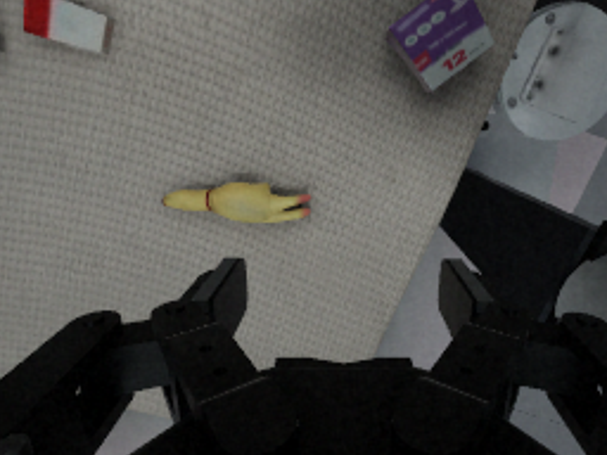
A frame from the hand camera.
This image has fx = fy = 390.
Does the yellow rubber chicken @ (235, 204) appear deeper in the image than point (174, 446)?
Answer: Yes.
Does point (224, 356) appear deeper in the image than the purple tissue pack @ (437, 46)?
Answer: No.
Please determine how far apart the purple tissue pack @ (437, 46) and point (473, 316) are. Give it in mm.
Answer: 292 mm.
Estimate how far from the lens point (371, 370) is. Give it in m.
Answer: 0.083 m.
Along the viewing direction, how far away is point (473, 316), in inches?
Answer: 4.3 in.
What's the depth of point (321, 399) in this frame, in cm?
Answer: 7.6 cm.
